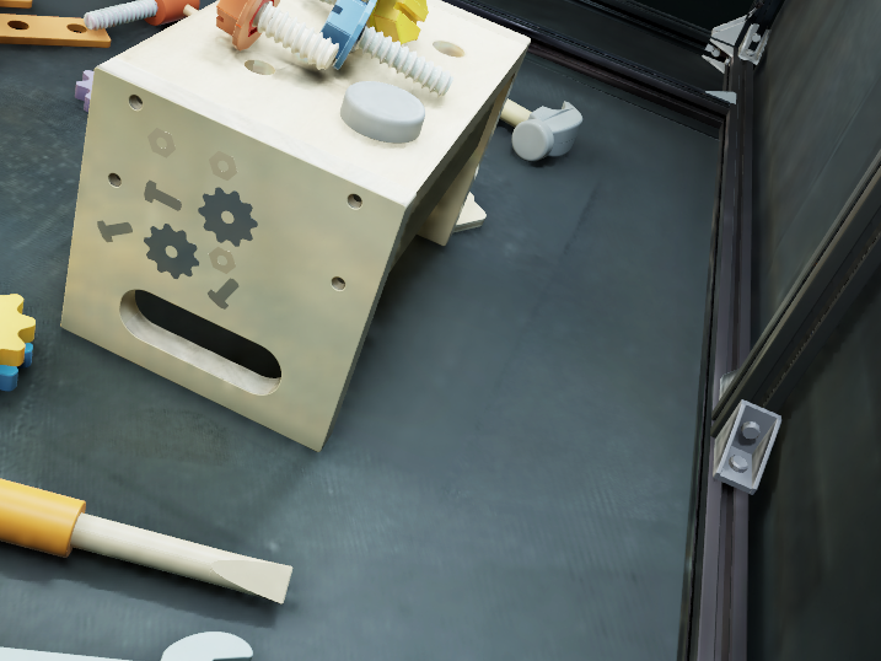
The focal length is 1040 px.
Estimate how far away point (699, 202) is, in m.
0.734
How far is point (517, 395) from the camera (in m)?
0.503
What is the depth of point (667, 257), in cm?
65.6
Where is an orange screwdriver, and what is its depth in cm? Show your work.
Location: (6, 503)
Endpoints: (59, 556), (74, 498)
Size in the image = √((74 - 59)² + (556 - 498)²) = 60 px
Real size ≈ 1.9 cm
Depth = focal length × real size / size in the image = 1040 × 1.9 / 60 = 32.9 cm
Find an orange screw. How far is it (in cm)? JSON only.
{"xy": [245, 22], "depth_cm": 40.2}
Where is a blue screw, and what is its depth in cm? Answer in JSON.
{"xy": [355, 31], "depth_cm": 41.1}
